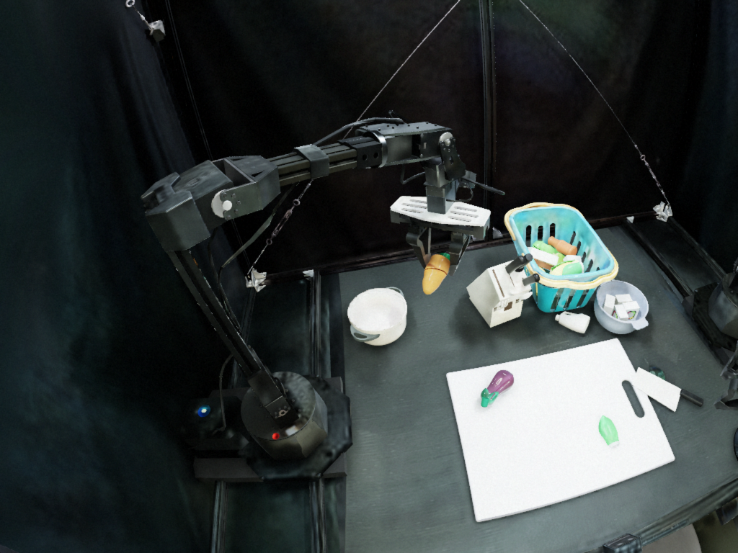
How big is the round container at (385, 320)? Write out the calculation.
Real span ≈ 11.7 cm
Edge pixels: (350, 321), (407, 311)
Span in the image = √((407 - 350)² + (321 - 311)²) = 58 px
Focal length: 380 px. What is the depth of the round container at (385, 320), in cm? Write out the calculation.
Distance from the camera = focal length · real span / span in the image = 380 · 11.7 / 58 = 76.7 cm
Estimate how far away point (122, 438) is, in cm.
38.4
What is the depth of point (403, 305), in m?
0.77
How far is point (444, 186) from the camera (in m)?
0.52
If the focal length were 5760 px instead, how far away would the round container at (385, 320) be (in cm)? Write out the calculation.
Distance from the camera = focal length · real span / span in the image = 5760 · 11.7 / 58 = 1161.9 cm
